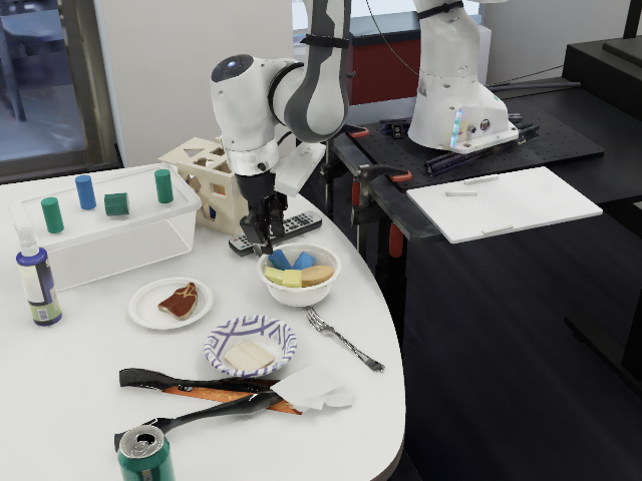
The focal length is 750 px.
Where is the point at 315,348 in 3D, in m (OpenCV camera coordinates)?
(-0.009, 0.181, 1.256)

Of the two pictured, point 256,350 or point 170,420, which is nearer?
point 170,420

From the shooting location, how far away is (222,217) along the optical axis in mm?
1546

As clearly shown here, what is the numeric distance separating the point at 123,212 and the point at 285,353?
424mm

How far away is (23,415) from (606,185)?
1100 millimetres

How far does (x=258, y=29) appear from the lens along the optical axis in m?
2.860

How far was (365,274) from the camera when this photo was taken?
1.436m

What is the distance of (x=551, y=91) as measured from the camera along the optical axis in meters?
1.842

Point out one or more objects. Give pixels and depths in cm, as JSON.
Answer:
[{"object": "brown toy food", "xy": [181, 310], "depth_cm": 132.4}, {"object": "white translucent plastic bin", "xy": [75, 273], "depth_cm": 139.1}, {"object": "blue spray bottle", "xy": [37, 274], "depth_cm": 125.4}, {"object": "white rectangular slab", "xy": [489, 210], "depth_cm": 132.8}, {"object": "white napkin", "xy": [311, 394], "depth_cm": 111.6}]

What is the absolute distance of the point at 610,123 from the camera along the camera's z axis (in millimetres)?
1674

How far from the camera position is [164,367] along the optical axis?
122.2 centimetres

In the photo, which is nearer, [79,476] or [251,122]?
[79,476]

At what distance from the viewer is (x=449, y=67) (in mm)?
1402

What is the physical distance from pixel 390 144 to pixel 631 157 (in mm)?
490

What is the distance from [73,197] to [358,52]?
1.918 m

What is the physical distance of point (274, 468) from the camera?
104.3 cm

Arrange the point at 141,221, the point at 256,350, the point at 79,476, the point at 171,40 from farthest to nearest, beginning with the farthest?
the point at 171,40, the point at 141,221, the point at 256,350, the point at 79,476

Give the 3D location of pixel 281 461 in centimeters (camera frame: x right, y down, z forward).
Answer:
(-5.6, 31.2, 105.4)
